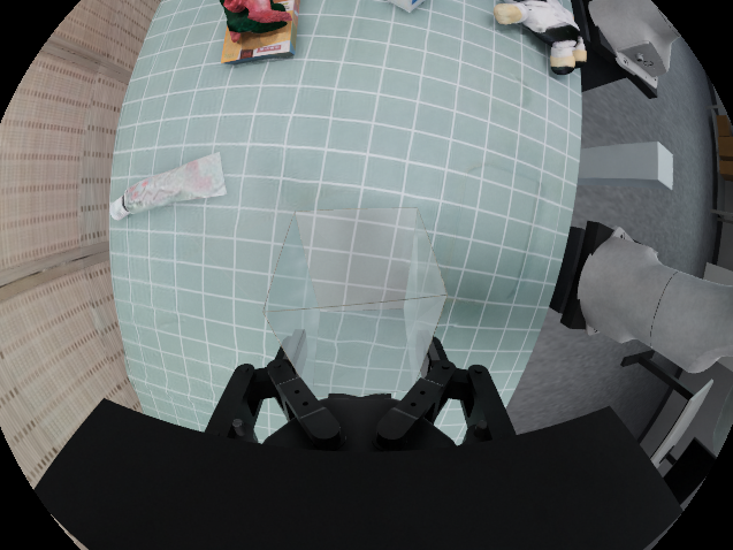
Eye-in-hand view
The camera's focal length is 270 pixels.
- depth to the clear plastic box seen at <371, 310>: 5 inches
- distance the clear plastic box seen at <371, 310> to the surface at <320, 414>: 2 inches
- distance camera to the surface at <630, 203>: 41 inches
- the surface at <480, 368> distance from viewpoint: 5 inches
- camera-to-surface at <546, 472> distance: 1 inch
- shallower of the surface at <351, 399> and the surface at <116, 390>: the surface at <351, 399>
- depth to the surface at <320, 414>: 4 inches
